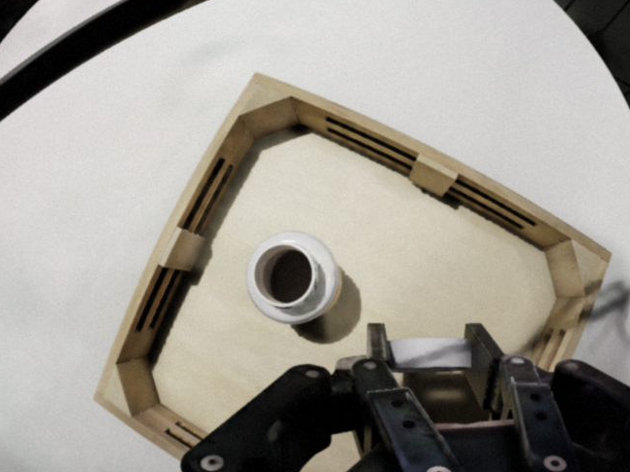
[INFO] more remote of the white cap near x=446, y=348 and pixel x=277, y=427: the white cap near x=446, y=348
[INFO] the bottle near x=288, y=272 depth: 30.0 centimetres
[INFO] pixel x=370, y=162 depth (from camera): 31.0 centimetres
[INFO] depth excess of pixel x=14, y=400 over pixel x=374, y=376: 20.5 centimetres
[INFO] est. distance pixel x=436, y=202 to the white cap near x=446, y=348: 18.1 centimetres
